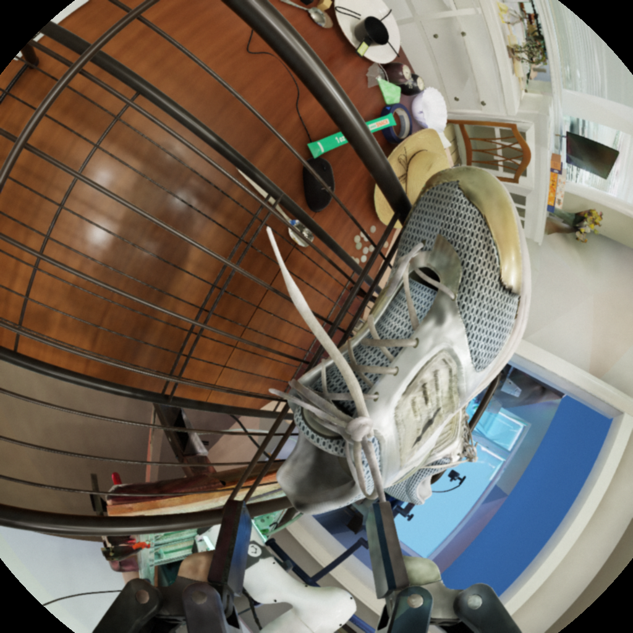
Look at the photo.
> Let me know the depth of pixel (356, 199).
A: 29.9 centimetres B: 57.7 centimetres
B: 57.7 centimetres
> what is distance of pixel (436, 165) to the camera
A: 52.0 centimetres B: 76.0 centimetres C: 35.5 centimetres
A: 52.0 centimetres
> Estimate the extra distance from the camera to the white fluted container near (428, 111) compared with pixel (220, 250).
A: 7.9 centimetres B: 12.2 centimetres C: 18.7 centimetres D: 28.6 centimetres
C: 18.7 centimetres
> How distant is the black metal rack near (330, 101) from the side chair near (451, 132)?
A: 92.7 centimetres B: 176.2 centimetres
B: 176.2 centimetres
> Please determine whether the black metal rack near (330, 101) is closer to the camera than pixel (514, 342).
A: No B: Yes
B: Yes
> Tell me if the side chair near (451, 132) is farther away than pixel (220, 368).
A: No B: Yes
B: Yes
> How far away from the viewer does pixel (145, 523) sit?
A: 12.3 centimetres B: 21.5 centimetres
A: 12.3 centimetres
